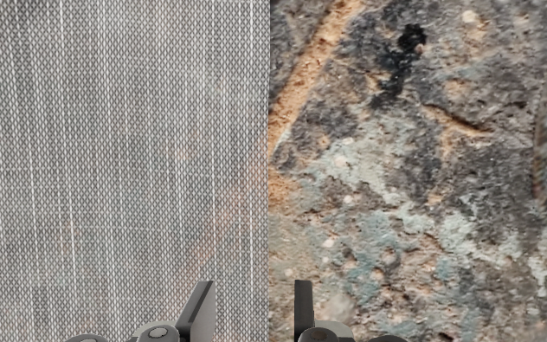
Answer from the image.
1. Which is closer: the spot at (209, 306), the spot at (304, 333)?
spot at (304, 333)
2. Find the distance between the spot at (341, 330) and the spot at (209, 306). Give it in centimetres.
5.4
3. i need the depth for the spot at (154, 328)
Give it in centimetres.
12.1
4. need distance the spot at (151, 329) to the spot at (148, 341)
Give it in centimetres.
0.6
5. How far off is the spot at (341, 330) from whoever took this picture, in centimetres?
12.6
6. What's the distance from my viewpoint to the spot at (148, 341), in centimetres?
11.4
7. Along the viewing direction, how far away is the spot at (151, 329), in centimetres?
12.0
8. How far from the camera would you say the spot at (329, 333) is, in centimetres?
11.6
